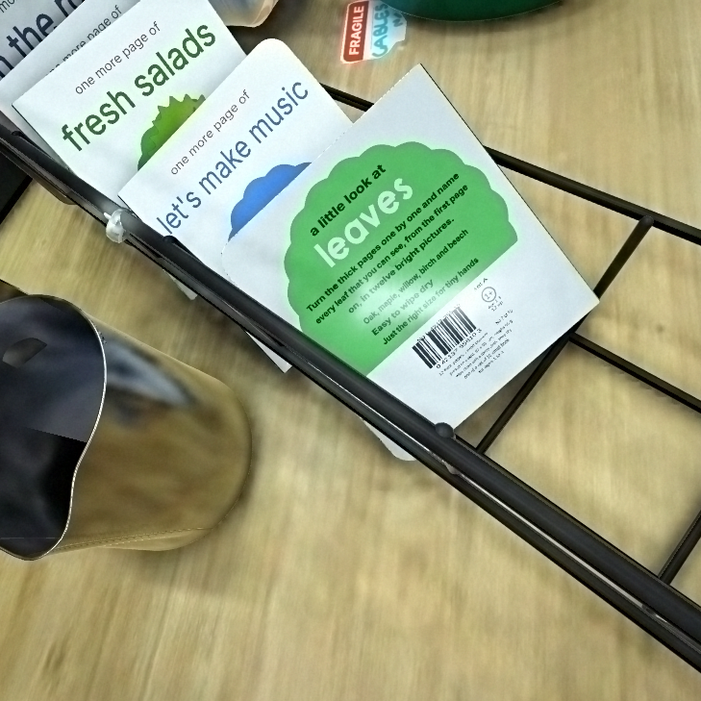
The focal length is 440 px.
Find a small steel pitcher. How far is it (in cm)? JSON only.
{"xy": [43, 395], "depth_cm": 17.0}
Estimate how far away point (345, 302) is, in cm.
14.8
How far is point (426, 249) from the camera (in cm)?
14.7
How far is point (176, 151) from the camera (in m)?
0.17
